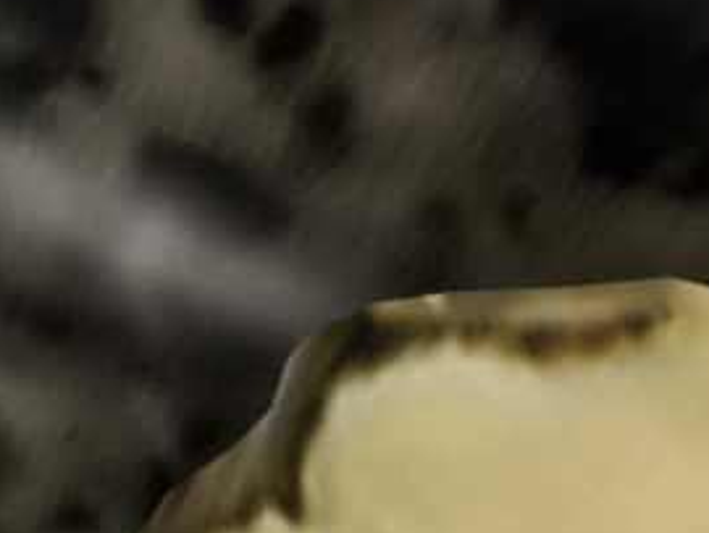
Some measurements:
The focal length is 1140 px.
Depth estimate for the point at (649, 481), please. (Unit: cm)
~9 cm
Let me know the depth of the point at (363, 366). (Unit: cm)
~9 cm
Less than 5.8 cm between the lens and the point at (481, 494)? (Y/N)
N
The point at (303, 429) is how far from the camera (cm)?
~9 cm
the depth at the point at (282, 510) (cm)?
~9 cm
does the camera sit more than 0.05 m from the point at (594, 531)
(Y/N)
Y
